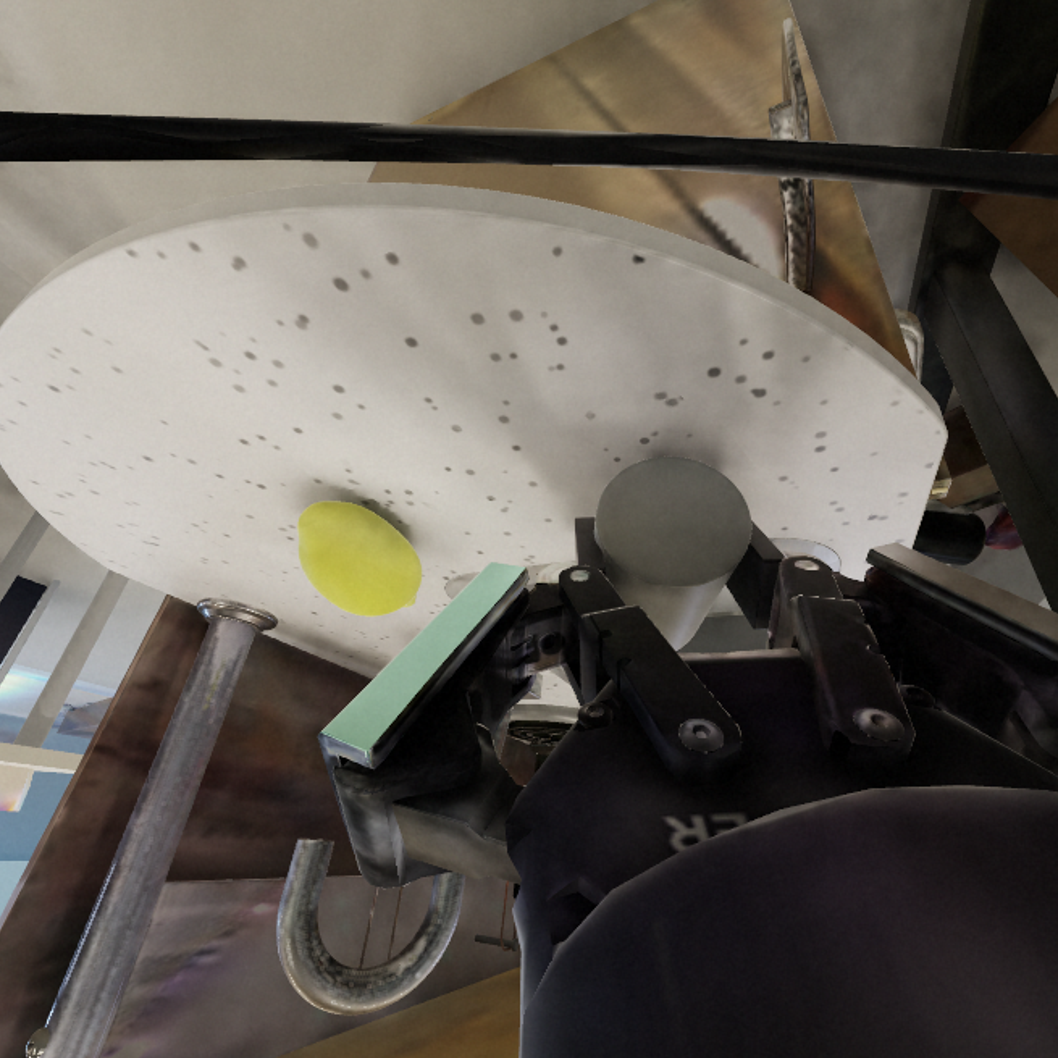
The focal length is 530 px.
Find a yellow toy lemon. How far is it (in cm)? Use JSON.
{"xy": [364, 585], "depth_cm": 19.7}
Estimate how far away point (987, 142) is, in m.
0.51
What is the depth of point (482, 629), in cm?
10.3
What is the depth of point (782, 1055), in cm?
3.1
